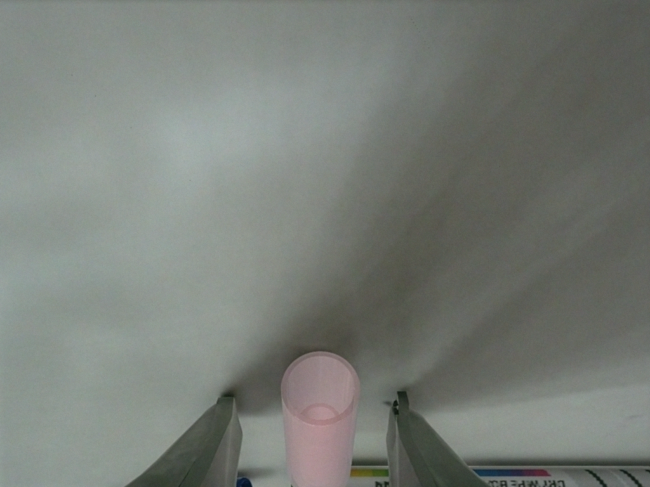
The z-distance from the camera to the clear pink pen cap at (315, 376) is 10.3 centimetres.
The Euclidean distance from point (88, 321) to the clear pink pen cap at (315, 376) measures 3.9 centimetres.
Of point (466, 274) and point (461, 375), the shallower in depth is point (466, 274).
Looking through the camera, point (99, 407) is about 11.7 centimetres away.
